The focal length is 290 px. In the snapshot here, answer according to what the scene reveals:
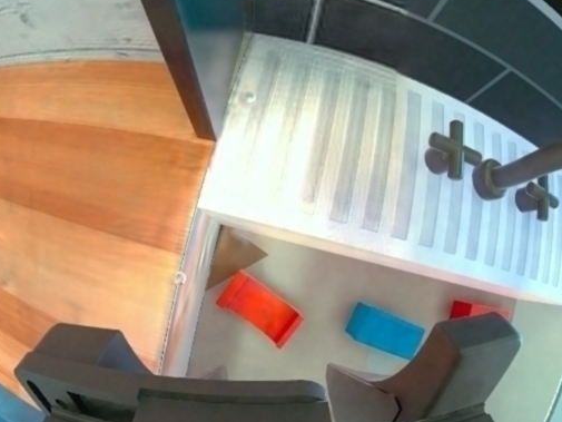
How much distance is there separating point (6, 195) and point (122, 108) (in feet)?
0.347

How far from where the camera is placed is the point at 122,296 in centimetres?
13.6

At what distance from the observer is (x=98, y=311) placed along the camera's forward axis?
133 millimetres

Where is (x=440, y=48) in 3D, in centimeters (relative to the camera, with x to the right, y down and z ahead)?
(9.1, -9.3, 13.2)

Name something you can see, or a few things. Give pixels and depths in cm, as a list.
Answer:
- blue block [387, 331]: 20.5 cm
- red arch [237, 292]: 21.0 cm

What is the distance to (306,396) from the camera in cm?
3.6

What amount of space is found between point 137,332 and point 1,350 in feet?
0.406

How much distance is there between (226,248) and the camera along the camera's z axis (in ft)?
0.766

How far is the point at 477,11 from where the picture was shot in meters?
0.096

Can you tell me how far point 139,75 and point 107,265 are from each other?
117 mm

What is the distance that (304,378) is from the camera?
0.223 metres

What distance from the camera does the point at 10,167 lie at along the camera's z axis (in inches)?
5.49

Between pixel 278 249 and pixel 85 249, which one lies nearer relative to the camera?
pixel 85 249

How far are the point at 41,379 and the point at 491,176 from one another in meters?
0.213

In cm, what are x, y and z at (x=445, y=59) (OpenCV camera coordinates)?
(9.8, -9.0, 13.9)

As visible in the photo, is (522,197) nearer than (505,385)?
Yes

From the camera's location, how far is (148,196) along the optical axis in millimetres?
144

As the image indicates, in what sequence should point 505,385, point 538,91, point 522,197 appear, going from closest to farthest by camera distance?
1. point 538,91
2. point 522,197
3. point 505,385
